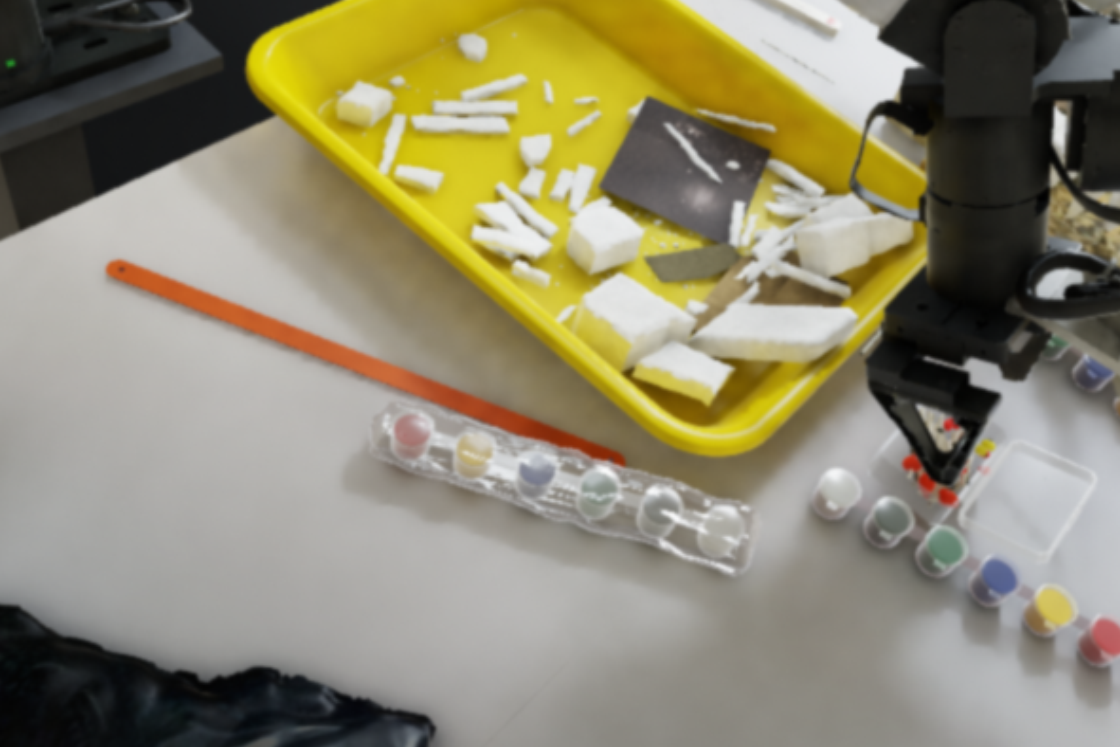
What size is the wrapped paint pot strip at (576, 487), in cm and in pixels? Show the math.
Real size ~ 20.3 cm
Edge pixels: (371, 423), (755, 544)
Size in the image = sqrt((755 - 371)**2 + (544 - 423)**2) = 403 px
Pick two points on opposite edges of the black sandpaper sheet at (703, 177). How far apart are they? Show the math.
Real size ~ 9.6 cm
Edge pixels: (623, 141), (752, 200)
Size in the image = sqrt((752 - 623)**2 + (200 - 141)**2) = 142 px
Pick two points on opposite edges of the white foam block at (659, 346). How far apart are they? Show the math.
Real size ~ 9.2 cm
Edge pixels: (581, 299), (721, 385)
Size in the image = sqrt((721 - 581)**2 + (385 - 299)**2) = 164 px
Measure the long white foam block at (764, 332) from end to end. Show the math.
Real size ~ 8.5 cm
Edge pixels: (699, 330), (847, 336)
Size in the image = sqrt((847 - 699)**2 + (336 - 330)**2) = 148 px
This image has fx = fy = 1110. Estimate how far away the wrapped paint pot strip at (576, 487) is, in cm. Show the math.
Distance from the camera = focal length * real size / size in the image = 1110 * 20.3 / 403 = 55.9 cm
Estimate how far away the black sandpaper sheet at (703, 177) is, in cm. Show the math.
Distance from the camera = focal length * real size / size in the image = 1110 * 9.6 / 142 = 75.0 cm
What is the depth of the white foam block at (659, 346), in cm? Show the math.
Distance from the camera = focal length * real size / size in the image = 1110 * 9.2 / 164 = 62.3 cm
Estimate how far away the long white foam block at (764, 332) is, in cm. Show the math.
Distance from the camera = focal length * real size / size in the image = 1110 * 8.5 / 148 = 63.8 cm
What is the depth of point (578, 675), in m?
0.521
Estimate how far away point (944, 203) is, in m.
0.522
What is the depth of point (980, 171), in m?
0.500
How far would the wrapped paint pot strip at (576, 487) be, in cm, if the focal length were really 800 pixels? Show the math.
Distance from the camera = focal length * real size / size in the image = 800 * 20.3 / 403 = 40.3 cm
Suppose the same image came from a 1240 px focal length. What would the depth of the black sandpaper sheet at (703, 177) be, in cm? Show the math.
Distance from the camera = focal length * real size / size in the image = 1240 * 9.6 / 142 = 83.8 cm
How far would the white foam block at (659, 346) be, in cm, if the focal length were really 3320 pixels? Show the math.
Distance from the camera = focal length * real size / size in the image = 3320 * 9.2 / 164 = 186.2 cm
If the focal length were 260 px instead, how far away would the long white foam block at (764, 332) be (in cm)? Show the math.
Distance from the camera = focal length * real size / size in the image = 260 * 8.5 / 148 = 14.9 cm
